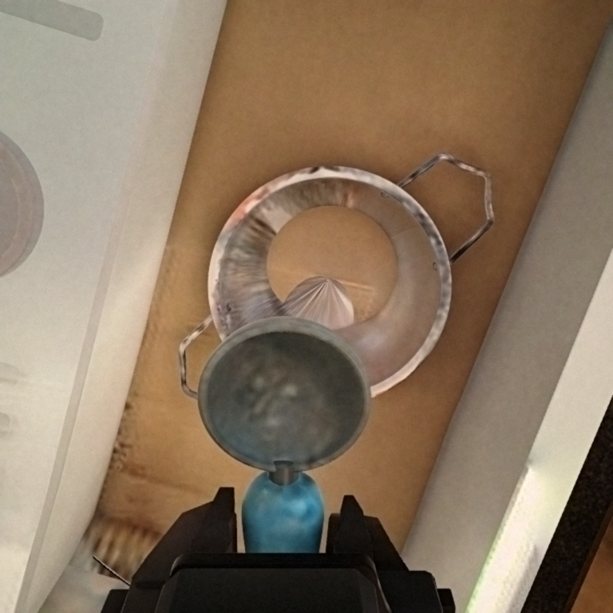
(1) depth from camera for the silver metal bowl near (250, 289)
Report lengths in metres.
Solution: I'd say 0.313 m.
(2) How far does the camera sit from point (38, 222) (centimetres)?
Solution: 21.0 cm from the camera.
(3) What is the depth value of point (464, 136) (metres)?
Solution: 0.297 m.
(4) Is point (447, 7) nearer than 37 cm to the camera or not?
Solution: Yes.
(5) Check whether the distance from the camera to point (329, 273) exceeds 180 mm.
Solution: Yes.
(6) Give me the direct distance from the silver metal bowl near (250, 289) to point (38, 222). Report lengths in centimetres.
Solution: It comes to 11.8 cm.
